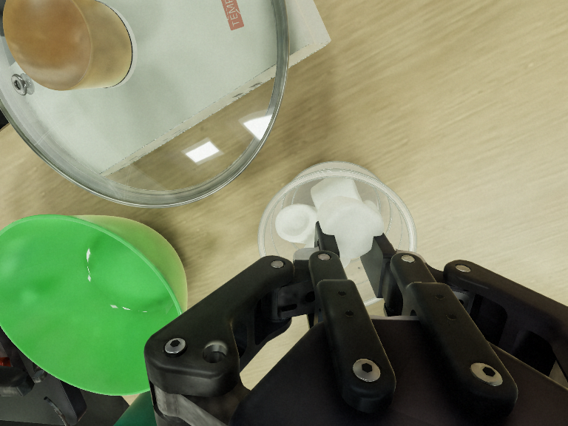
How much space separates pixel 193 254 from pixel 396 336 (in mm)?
223

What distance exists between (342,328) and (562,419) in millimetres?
47

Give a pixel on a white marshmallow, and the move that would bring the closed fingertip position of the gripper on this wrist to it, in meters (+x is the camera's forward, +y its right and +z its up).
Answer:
(286, 225), offset (0.052, -0.030, 0.004)

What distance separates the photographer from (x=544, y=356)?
0.344 feet

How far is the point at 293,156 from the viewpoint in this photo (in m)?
0.24

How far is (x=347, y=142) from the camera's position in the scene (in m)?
0.23

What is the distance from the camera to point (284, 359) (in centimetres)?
8.1

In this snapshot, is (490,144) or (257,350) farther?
(490,144)

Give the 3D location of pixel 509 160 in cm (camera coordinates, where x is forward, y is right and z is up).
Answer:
(21.5, 15.0, 3.5)

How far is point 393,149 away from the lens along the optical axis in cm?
22.4

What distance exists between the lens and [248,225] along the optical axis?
26.3 centimetres

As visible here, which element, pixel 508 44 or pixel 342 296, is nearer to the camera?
pixel 342 296

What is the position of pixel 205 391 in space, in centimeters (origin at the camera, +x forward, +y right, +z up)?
(7.6, -1.9, -4.2)

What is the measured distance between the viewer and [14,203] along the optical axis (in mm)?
292

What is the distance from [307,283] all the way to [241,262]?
0.17 meters

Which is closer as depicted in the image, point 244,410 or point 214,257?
point 244,410

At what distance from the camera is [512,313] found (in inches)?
3.99

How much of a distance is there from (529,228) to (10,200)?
42.6 cm
